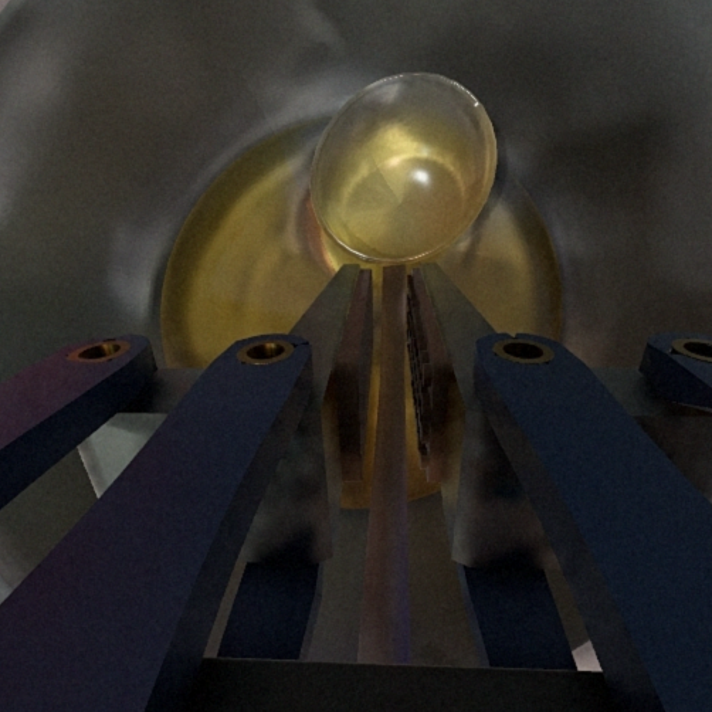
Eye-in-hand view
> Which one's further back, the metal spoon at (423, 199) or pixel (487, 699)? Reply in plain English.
The metal spoon at (423, 199) is deeper.
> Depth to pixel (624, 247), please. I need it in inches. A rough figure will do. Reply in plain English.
4 inches from the camera.
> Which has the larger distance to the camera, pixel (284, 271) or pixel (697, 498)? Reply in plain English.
Pixel (284, 271) is the farther one.
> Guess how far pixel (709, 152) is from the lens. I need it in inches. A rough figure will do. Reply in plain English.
About 3 inches.
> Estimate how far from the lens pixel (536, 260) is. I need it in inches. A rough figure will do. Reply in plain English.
Looks like 5 inches.
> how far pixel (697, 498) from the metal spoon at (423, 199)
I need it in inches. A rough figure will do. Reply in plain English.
It's about 5 inches.
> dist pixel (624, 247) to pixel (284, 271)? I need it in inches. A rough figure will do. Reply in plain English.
About 4 inches apart.
